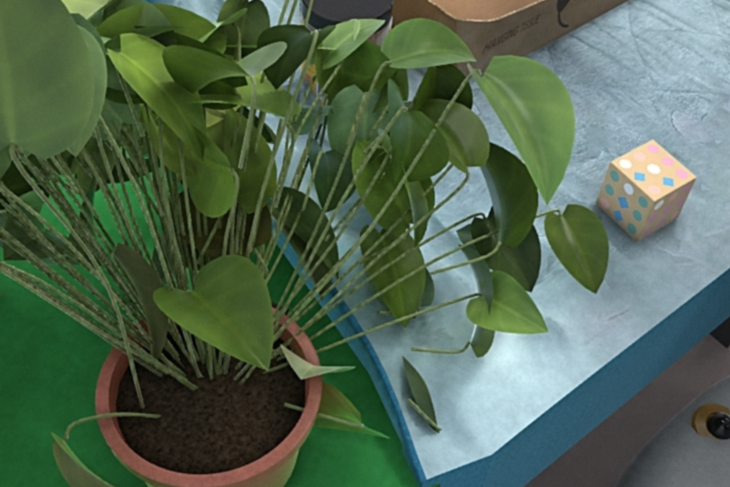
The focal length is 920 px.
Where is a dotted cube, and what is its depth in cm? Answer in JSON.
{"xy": [639, 174], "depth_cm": 81.3}
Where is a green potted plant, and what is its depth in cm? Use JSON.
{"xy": [136, 84], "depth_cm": 51.0}
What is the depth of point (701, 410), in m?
1.293
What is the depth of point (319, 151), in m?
0.677
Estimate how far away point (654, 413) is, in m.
1.595
